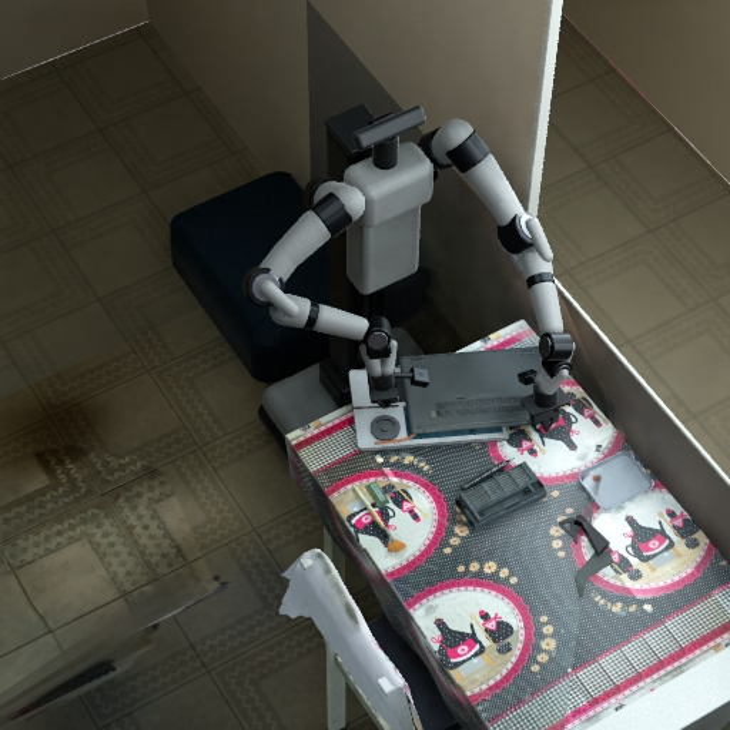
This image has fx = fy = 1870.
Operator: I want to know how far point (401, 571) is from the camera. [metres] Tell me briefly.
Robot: Estimated at 4.23 meters.
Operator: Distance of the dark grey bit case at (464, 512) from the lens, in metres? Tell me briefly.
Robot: Somewhere near 4.32 meters.
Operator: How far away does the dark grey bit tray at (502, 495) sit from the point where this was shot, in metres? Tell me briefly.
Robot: Looks like 4.31 meters.
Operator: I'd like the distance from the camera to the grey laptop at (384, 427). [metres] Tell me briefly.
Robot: That's 4.45 meters.
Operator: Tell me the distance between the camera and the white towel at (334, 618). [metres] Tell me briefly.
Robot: The white towel at (334, 618) sits about 4.05 meters away.
